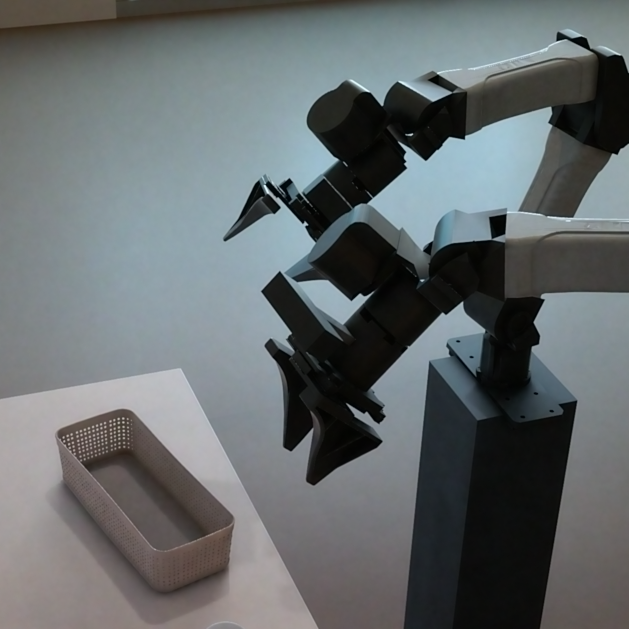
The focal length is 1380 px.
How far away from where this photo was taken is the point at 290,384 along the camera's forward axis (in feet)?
4.113

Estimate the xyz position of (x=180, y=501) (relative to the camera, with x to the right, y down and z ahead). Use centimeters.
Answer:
(-14.7, 20.5, 151.2)

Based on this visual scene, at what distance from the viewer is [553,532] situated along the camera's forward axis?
183.6 centimetres

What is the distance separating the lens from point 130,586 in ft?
4.611

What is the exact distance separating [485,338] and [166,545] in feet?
1.648

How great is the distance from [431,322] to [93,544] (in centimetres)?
47.9

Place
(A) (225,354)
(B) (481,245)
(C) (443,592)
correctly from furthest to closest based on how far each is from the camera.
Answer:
1. (A) (225,354)
2. (C) (443,592)
3. (B) (481,245)

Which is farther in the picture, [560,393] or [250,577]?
[560,393]

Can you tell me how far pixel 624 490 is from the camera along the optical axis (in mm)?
2801

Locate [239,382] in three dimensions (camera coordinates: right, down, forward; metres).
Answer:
(-0.169, 0.152, 3.085)

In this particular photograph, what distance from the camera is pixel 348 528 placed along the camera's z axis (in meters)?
2.667

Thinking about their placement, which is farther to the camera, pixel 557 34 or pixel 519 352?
pixel 519 352

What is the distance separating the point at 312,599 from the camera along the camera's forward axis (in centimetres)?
249.5

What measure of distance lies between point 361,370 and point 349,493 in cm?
158.5

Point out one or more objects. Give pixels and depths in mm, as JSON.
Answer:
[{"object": "grey plastic basket", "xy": [117, 493], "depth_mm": 1529}]

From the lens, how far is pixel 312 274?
59.14 inches

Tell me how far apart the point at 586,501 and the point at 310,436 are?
1.924 ft

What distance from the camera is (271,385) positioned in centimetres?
307.8
